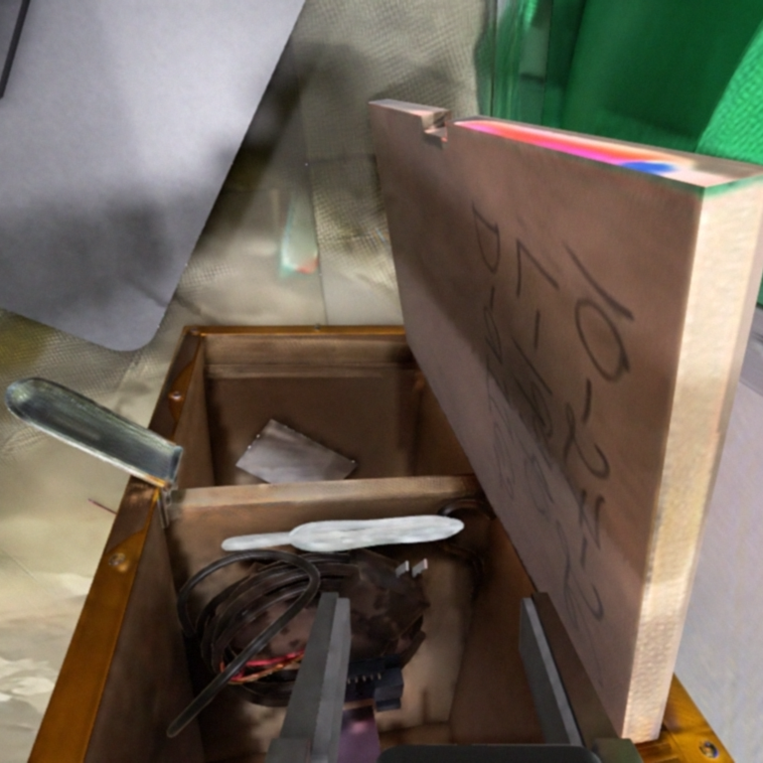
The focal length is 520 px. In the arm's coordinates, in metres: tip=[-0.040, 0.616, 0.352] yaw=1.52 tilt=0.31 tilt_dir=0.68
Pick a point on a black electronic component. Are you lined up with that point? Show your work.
Black electronic component: at (381, 675)
Spot straight below the gripper: (319, 235)
Gap right in the image ~ 0.004 m
Gap up in the image ~ -0.218 m
Image right, in the arm's axes = (cos(yaw), sin(yaw)) = (cos(1.52), sin(1.52)) = (0.051, 0.999)
Image up, in the arm's axes = (-sin(yaw), cos(yaw)) = (-0.999, 0.051)
Move = gap right * image right + gap up * image up = 0.004 * (0.051, 0.999) + (-0.218) * (-0.999, 0.051) = (0.218, -0.007) m
Goal = tip + move = (-0.040, 0.616) + (0.218, -0.007) = (0.178, 0.609) m
Length of the move = sqrt(0.218**2 + (-0.007)**2) = 0.218 m
Lined up (within 0.02 m)? 0.218 >= 0.02, so no
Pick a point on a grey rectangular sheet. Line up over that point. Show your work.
Grey rectangular sheet: at (289, 448)
Spot straight below the gripper: (319, 235)
Gap right in the image ~ -0.048 m
Gap up in the image ~ -0.201 m
Image right, in the arm's axes = (cos(yaw), sin(yaw)) = (cos(1.52), sin(1.52)) = (0.051, 0.999)
Image up, in the arm's axes = (-sin(yaw), cos(yaw)) = (-0.999, 0.051)
Move = gap right * image right + gap up * image up = -0.048 * (0.051, 0.999) + (-0.201) * (-0.999, 0.051) = (0.198, -0.058) m
Goal = tip + move = (-0.040, 0.616) + (0.198, -0.058) = (0.158, 0.558) m
Length of the move = sqrt(0.198**2 + (-0.058)**2) = 0.206 m
Lined up to begin with (within 0.02 m)? 0.206 >= 0.02, so no
